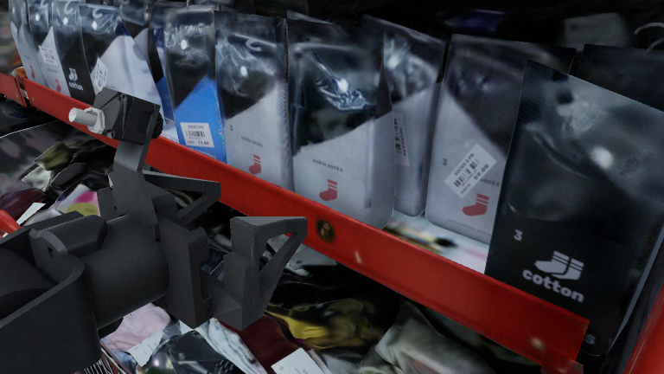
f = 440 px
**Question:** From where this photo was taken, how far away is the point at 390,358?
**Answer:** ~59.4 cm

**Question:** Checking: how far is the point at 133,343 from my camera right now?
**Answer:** ~62.8 cm

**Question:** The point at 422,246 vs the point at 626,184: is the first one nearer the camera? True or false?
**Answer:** false

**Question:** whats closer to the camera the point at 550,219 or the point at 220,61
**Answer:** the point at 550,219

